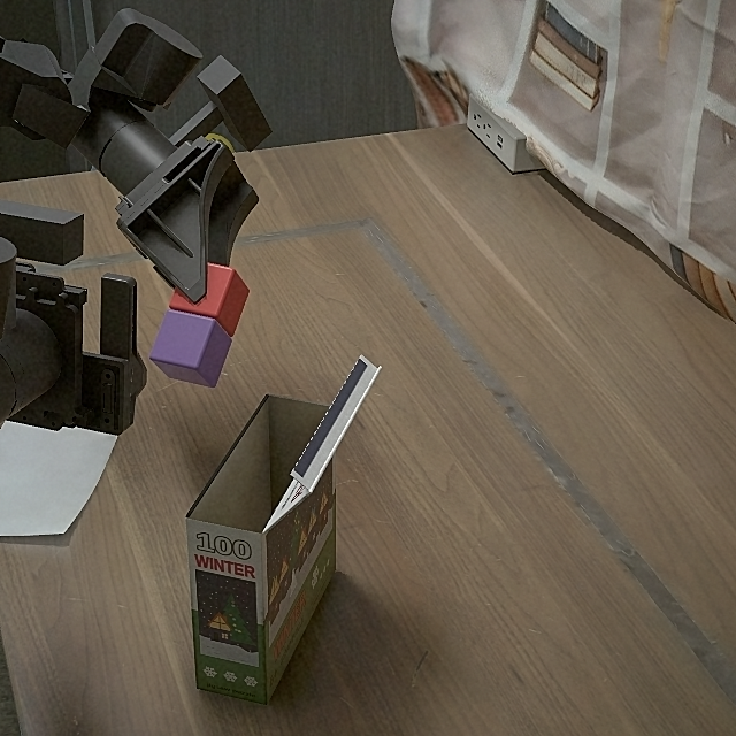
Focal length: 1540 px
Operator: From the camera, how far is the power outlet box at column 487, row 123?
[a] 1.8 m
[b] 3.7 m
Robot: [a] 1.8 m
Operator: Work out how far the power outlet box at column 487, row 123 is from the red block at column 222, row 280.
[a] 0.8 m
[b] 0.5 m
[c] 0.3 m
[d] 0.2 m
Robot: [a] 0.8 m
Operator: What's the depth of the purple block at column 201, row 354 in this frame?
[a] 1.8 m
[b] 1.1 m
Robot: [b] 1.1 m
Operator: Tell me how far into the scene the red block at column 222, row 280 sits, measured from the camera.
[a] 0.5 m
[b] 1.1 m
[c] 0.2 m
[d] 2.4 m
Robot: [b] 1.1 m
